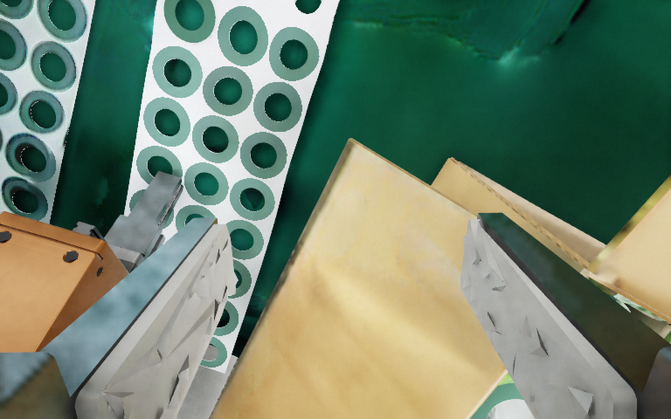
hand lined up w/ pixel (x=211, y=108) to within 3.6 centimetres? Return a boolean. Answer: false
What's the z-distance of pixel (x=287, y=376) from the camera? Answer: 17.7 centimetres
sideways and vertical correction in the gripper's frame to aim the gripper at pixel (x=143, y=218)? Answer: left by 12.5 centimetres, down by 5.7 centimetres
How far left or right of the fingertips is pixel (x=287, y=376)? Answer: left by 2.7 centimetres
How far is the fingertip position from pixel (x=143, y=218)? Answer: 20.4 centimetres
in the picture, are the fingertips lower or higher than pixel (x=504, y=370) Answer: higher
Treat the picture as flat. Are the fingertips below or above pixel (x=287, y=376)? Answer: above
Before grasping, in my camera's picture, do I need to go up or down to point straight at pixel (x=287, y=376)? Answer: down
